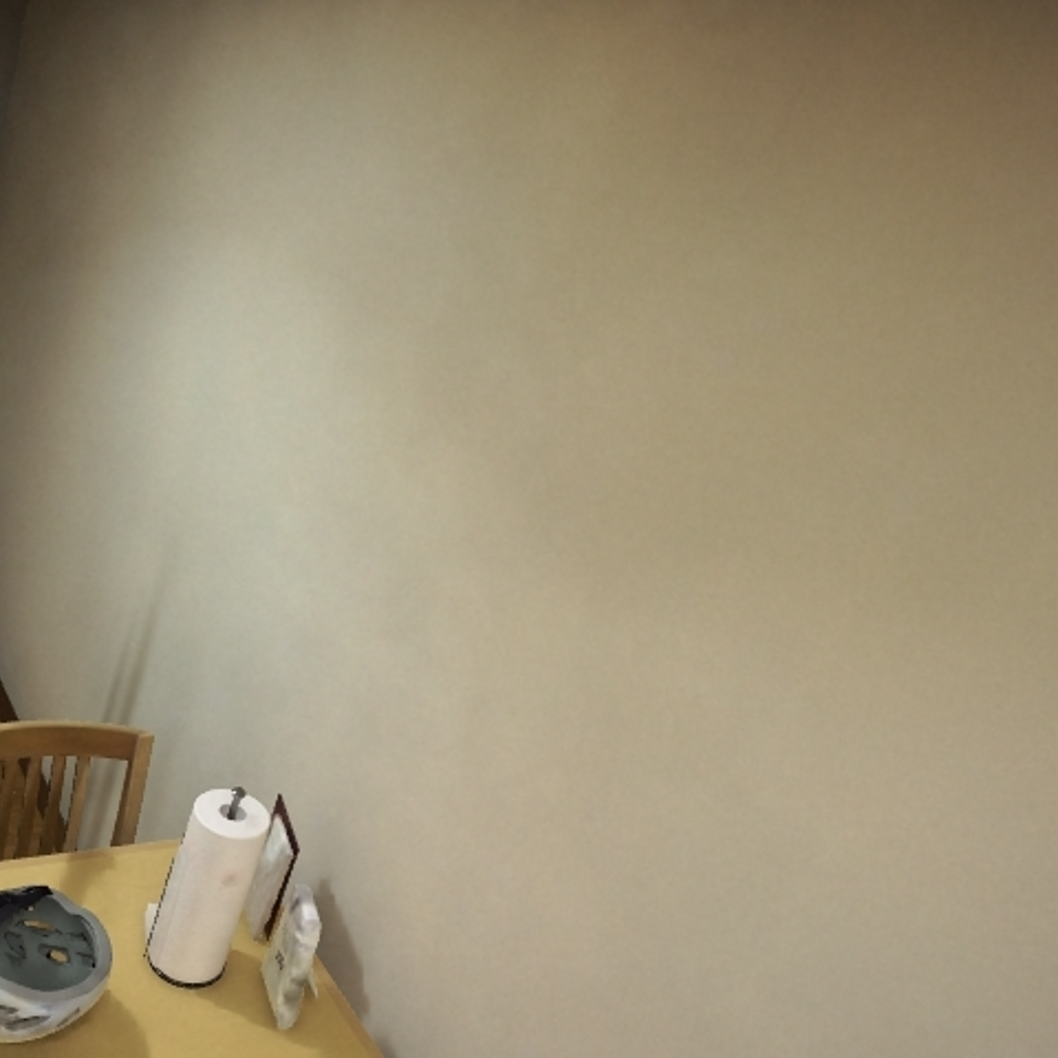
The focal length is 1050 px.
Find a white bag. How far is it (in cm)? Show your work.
Position in the image: (289, 937)
Endpoints: (285, 1029), (294, 886)
Span in the image = sqrt((294 - 285)^2 + (1029 - 886)^2) = 143 px
Physical span ≈ 21.3 cm
Distance = focal length * physical span / span in the image = 1050 * 21.3 / 143 = 156.4 cm
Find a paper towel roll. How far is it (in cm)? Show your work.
Position in the image: (219, 882)
Endpoints: (169, 874), (246, 899)
Span in the image = sqrt((246 - 169)^2 + (899 - 874)^2) = 81 px
Physical span ≈ 12.3 cm
Distance = focal length * physical span / span in the image = 1050 * 12.3 / 81 = 159.4 cm
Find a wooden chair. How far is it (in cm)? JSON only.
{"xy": [137, 754], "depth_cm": 204.0}
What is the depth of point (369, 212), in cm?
191.4
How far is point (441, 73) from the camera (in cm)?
176.6
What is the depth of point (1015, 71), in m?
1.02
